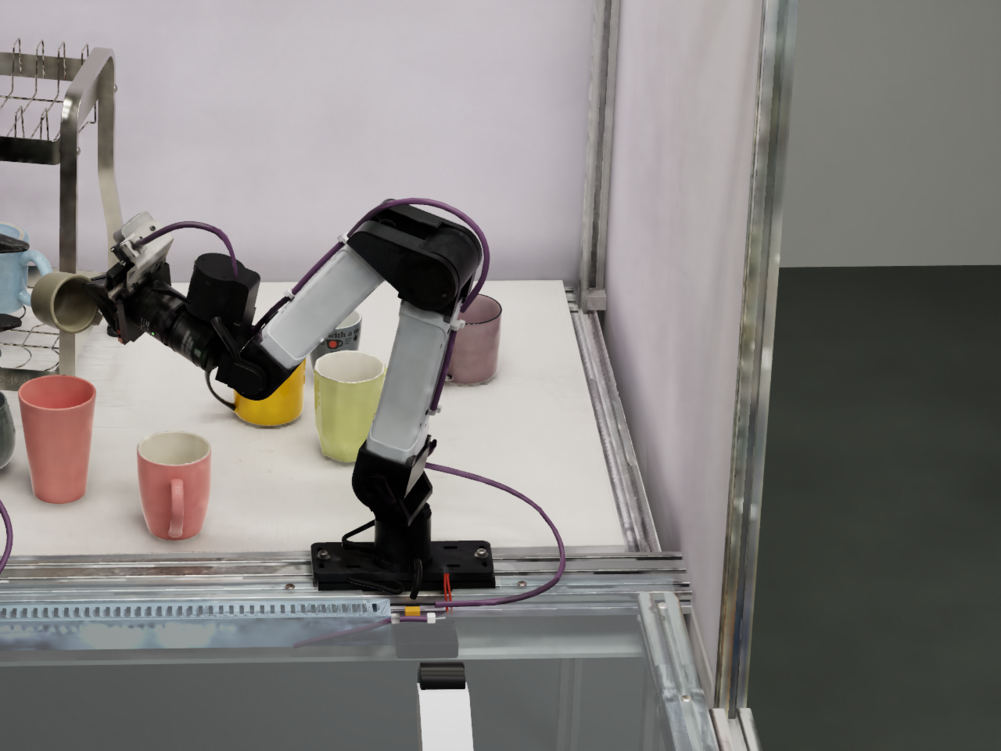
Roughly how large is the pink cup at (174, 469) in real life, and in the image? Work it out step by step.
True size ≈ 12.5 cm
Edges: (174, 431), (174, 540)
Apparent size = 540 − 431 = 109 px
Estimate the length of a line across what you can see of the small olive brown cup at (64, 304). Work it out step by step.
True size ≈ 7.5 cm
Edges: (53, 271), (74, 334)
Apparent size = √((74 − 53)² + (334 − 271)²) = 66 px
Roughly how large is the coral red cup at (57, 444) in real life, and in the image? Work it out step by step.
True size ≈ 14.7 cm
Edges: (57, 374), (57, 503)
Apparent size = 503 − 374 = 129 px
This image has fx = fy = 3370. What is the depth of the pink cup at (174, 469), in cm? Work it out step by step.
Distance = focal length × true size ÷ apparent size = 3370 × 12.5 ÷ 109 = 386.5 cm
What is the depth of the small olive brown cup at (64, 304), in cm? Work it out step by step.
Distance = focal length × true size ÷ apparent size = 3370 × 7.5 ÷ 66 = 383.0 cm
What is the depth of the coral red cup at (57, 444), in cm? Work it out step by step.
Distance = focal length × true size ÷ apparent size = 3370 × 14.7 ÷ 129 = 384.0 cm
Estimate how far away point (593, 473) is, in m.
3.960
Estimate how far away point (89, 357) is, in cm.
418.6
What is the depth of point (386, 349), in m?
4.236
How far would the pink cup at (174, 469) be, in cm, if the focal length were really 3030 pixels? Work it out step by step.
Distance = focal length × true size ÷ apparent size = 3030 × 12.5 ÷ 109 = 347.5 cm
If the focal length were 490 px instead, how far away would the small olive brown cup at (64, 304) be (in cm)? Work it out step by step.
Distance = focal length × true size ÷ apparent size = 490 × 7.5 ÷ 66 = 55.7 cm
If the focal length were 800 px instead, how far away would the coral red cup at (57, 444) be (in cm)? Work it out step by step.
Distance = focal length × true size ÷ apparent size = 800 × 14.7 ÷ 129 = 91.2 cm
